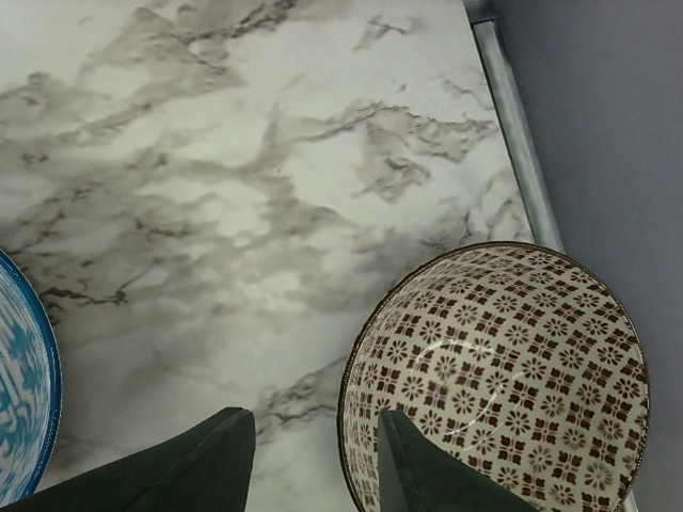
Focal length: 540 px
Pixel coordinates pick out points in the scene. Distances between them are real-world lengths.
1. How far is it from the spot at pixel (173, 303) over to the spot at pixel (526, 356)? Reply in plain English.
About 14.8 cm apart.
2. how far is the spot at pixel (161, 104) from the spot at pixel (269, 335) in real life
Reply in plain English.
About 10.1 cm.
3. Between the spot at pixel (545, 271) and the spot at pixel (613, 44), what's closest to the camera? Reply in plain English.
I'd say the spot at pixel (545, 271).
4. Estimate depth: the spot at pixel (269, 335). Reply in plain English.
It's 22.2 cm away.
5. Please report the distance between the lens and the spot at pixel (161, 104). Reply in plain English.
21.6 cm or so.
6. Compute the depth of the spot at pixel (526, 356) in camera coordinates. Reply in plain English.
About 22.8 cm.
